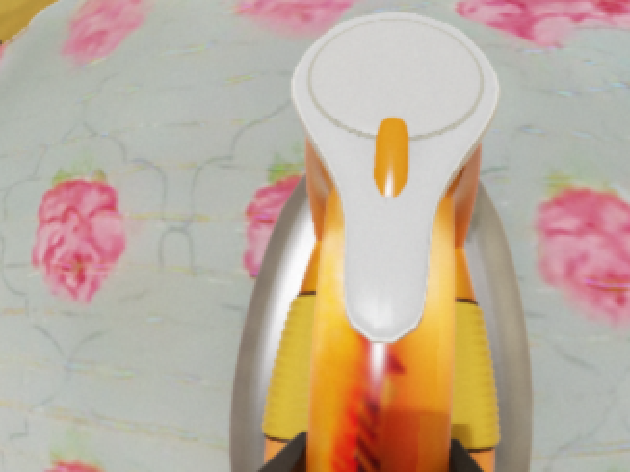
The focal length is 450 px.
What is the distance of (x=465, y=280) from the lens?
0.442 feet

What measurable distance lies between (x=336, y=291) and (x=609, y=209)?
191 millimetres

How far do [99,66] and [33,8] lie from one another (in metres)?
0.15

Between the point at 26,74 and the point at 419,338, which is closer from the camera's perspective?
the point at 419,338

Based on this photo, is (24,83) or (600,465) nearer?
(600,465)

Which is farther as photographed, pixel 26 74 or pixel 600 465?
pixel 26 74

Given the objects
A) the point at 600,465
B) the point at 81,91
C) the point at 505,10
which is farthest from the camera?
the point at 81,91

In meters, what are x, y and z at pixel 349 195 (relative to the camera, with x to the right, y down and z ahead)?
(0.007, -0.009, 0.096)

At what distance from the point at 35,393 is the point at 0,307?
0.207 ft

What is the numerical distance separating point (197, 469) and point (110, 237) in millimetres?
134

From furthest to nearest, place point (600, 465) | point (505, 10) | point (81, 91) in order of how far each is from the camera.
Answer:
point (81, 91)
point (505, 10)
point (600, 465)

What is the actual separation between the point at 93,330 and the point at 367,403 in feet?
0.66

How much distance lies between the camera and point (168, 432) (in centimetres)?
20.8

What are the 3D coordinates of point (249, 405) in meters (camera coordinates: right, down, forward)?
(-0.024, 0.058, 0.150)

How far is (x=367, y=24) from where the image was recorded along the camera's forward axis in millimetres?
115

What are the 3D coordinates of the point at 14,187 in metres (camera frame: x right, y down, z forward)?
(-0.205, -0.041, 0.264)

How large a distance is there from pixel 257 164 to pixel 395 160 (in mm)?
150

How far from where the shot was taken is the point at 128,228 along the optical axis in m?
0.24

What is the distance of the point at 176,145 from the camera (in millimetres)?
250

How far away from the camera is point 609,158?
0.695 ft

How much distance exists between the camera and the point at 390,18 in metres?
0.12

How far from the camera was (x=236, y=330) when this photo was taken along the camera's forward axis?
0.22m

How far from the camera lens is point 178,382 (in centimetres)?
21.3
